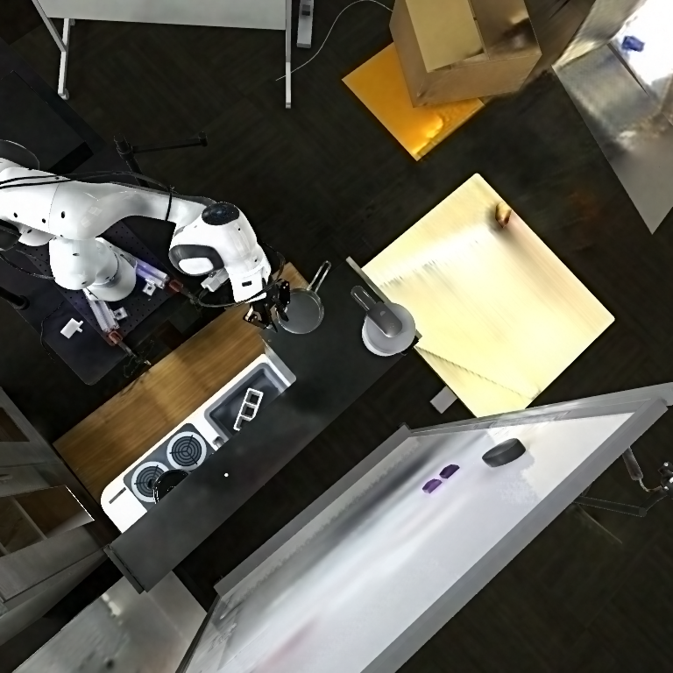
The distance separating the metal pan @ (x=302, y=301) and pixel (x=44, y=139) is roughly 112 cm.
The distance separating pixel (x=9, y=589) and pixel (x=178, y=260) is roughly 106 cm.
The distance separating pixel (x=63, y=464) and pixel (x=47, y=133) is roughly 140 cm.
The distance separating pixel (x=308, y=295) and pixel (x=235, y=262) is roughly 33 cm.
As for pixel (x=235, y=262) and the metal pan @ (x=302, y=301), the farther away is the metal pan @ (x=302, y=301).
Weighing pixel (x=308, y=295) against pixel (x=178, y=260) for camera distance, the nearer is pixel (x=178, y=260).
Measured from the camera, pixel (x=47, y=133) is 178 cm away.
